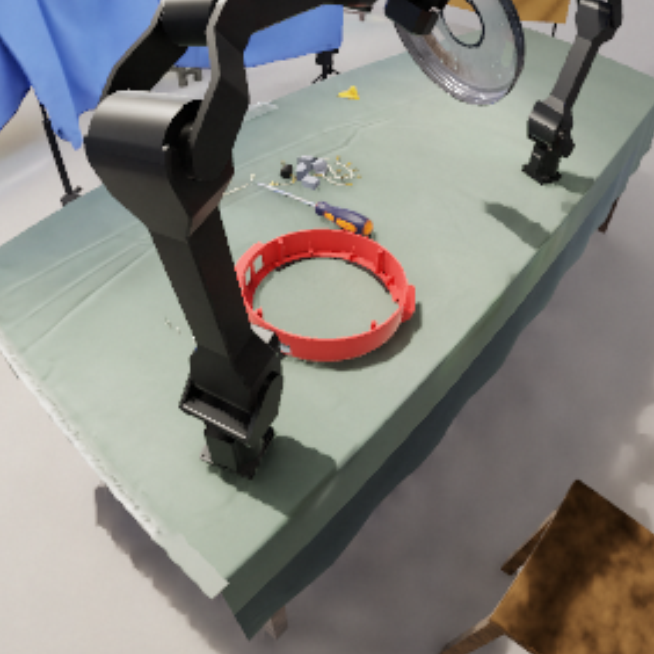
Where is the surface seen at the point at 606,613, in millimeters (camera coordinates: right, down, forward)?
(503, 474, 736)

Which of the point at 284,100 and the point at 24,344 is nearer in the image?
the point at 24,344

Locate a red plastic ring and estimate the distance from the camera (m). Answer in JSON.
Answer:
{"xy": [288, 246], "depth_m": 0.789}

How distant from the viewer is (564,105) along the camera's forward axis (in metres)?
0.88

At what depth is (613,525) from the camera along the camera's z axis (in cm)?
85.2

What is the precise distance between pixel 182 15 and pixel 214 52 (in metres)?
0.04

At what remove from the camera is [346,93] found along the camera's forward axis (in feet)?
4.15

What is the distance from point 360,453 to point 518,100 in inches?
46.78

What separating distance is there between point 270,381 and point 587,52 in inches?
33.86

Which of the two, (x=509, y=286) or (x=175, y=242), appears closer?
(x=175, y=242)

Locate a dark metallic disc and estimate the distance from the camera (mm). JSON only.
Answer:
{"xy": [490, 1], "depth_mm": 563}

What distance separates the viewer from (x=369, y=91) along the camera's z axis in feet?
4.25

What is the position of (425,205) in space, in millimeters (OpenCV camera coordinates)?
(177, -218, 918)

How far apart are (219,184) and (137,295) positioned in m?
0.49

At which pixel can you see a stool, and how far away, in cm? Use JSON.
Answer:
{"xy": [576, 606], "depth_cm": 74.8}

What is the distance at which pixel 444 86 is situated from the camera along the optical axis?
2.428 feet

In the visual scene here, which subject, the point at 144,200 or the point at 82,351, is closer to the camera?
the point at 144,200

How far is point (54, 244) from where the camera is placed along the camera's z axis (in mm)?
833

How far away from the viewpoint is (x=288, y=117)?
116.7 cm

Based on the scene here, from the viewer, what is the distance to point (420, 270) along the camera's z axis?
79.3 centimetres
